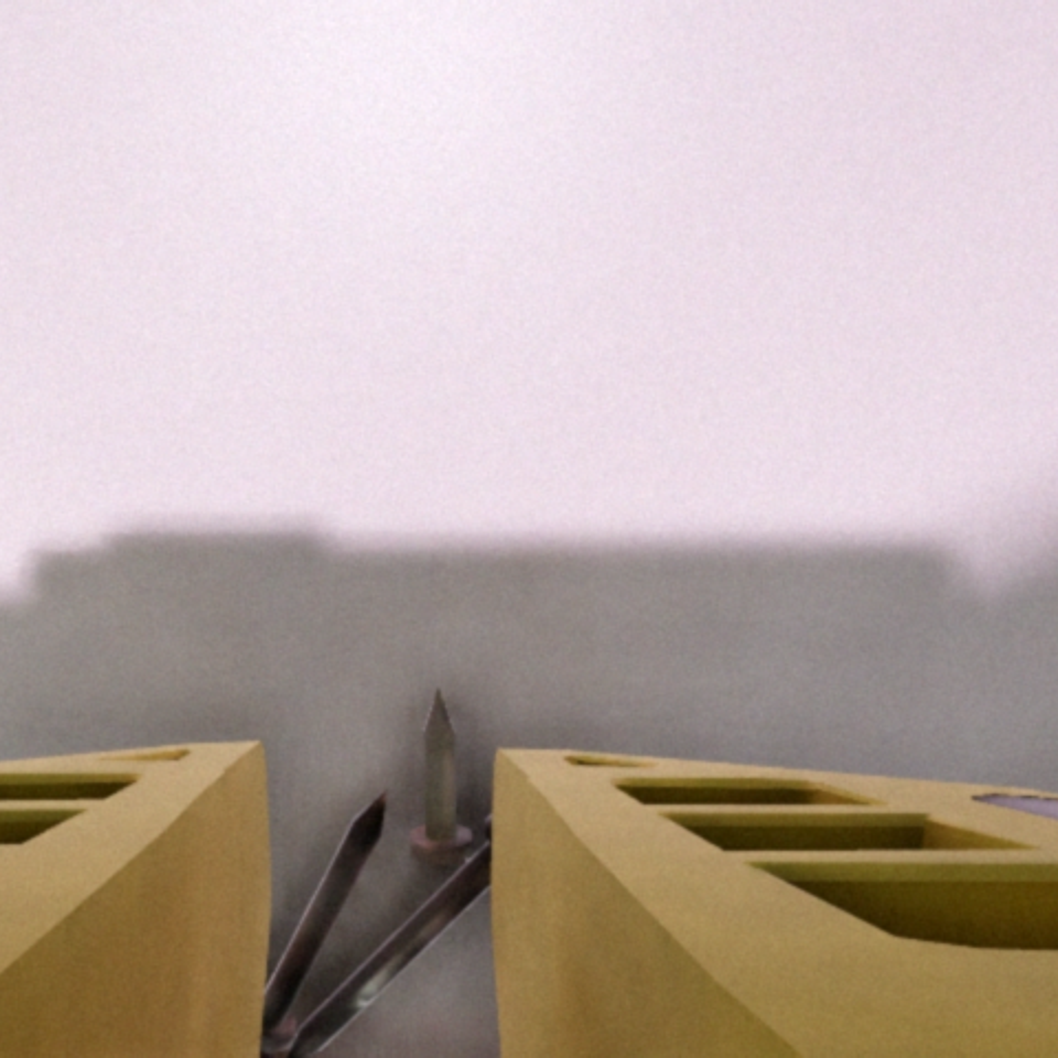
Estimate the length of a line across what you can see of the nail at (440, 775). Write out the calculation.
Physical size ≈ 1.5 cm
Endpoints: (440, 696), (440, 863)
Size in pixels = 863 − 696 = 167 px
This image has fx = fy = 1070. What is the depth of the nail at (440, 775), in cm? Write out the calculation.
Distance = focal length × physical size ÷ size in pixels = 1070 × 1.5 ÷ 167 = 9.6 cm
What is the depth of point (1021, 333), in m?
0.086
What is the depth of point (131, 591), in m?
0.094
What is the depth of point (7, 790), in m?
0.057
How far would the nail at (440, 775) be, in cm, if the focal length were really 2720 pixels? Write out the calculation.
Distance = focal length × physical size ÷ size in pixels = 2720 × 1.5 ÷ 167 = 24.4 cm
